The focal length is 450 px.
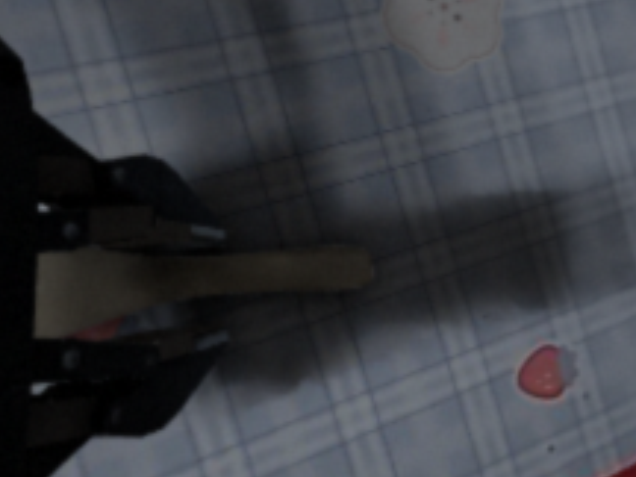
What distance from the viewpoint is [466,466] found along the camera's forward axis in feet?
0.637

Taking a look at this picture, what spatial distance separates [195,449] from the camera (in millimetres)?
190

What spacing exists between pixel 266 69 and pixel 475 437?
0.180 m

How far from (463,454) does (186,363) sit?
12.7 cm

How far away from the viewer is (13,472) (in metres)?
0.078

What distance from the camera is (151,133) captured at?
0.186m

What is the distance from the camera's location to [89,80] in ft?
0.605

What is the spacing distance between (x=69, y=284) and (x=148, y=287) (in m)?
0.023

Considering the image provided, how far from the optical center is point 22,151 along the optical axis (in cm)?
8.3

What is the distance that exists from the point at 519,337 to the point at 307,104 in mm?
139

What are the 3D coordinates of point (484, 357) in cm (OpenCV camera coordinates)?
(7.8, 5.2, 19.3)

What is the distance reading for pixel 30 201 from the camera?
0.275 ft

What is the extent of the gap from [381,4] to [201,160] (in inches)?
3.95

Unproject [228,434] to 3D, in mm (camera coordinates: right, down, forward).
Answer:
(-29, 74, 190)

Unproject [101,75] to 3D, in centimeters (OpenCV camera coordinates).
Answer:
(-7.5, -6.2, 18.5)

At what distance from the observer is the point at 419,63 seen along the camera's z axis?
0.189 meters

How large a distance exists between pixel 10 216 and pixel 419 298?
14.7 centimetres

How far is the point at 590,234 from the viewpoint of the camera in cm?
19.4
